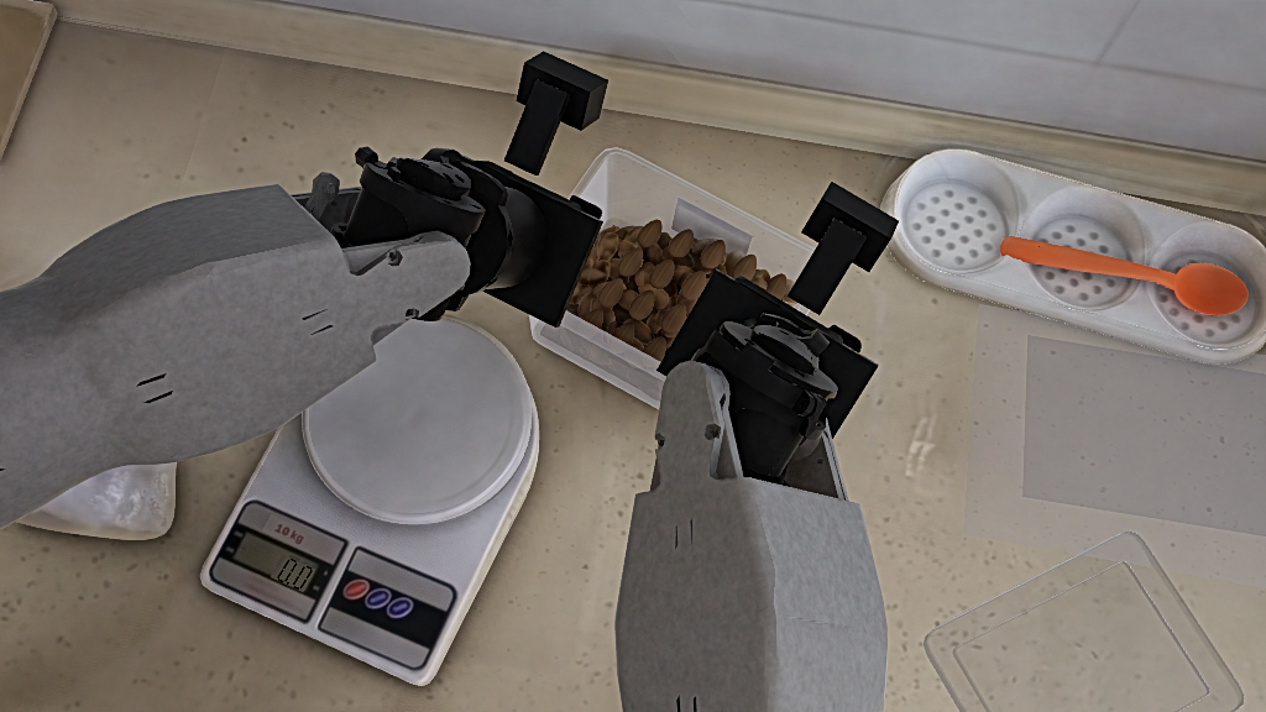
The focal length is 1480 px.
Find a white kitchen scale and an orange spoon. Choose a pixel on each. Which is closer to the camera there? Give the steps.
White kitchen scale: pixel (361, 556), depth ≈ 89.6 cm
Orange spoon: pixel (1228, 292), depth ≈ 103.3 cm
Compare the depths: 89.6 < 103.3
Answer: white kitchen scale
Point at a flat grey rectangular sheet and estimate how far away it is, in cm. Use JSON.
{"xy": [1138, 434], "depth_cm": 97.9}
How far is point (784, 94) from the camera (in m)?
1.035
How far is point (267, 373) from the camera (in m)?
0.661
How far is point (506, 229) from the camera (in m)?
0.763
